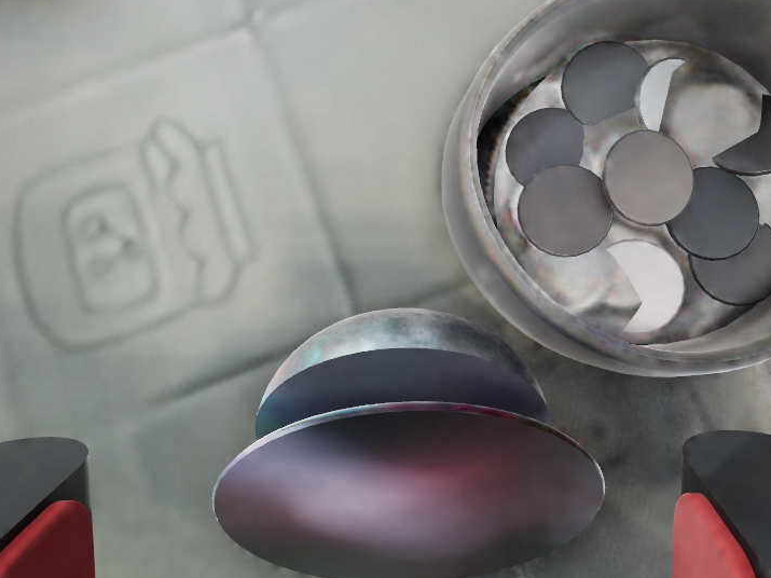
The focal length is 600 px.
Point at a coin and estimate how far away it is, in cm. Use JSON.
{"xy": [656, 281], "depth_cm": 14.7}
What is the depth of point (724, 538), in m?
0.08
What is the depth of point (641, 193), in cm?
14.7
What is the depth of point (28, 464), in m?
0.10
